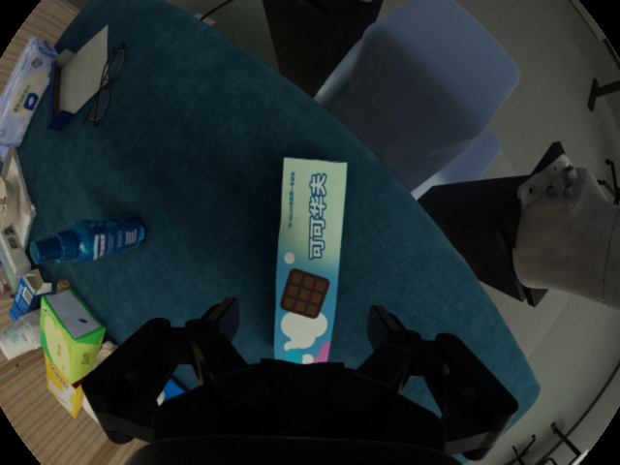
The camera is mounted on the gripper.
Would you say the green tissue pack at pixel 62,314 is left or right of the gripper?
left
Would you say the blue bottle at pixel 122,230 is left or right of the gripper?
left
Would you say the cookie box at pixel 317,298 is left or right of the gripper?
right
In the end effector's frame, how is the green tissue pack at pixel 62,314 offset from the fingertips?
0.361 m to the left / 0.075 m down / 0.062 m forward
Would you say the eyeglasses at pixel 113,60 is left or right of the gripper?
left
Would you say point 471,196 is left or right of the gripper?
right
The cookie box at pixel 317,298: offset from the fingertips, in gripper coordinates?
0.011 m to the right / 0.013 m down / 0.062 m forward
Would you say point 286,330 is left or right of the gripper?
left
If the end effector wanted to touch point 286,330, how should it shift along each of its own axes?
0.018 m to the left / 0.046 m down / 0.062 m forward
